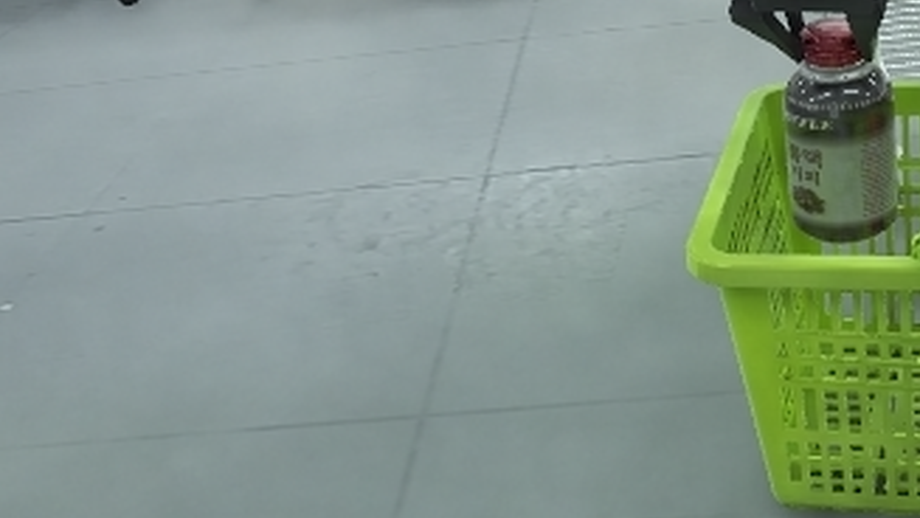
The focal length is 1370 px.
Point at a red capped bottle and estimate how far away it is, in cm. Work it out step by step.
Location: (856, 125)
Endpoints: (835, 68), (848, 244)
Size in pixels = sqrt((848 - 835)^2 + (244 - 68)^2) = 176 px
Actual size: about 10.8 cm
Distance = focal length * actual size / size in pixels = 1370 * 10.8 / 176 = 84.1 cm
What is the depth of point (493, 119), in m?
1.429
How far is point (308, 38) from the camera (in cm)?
176.6
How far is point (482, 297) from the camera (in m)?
1.086
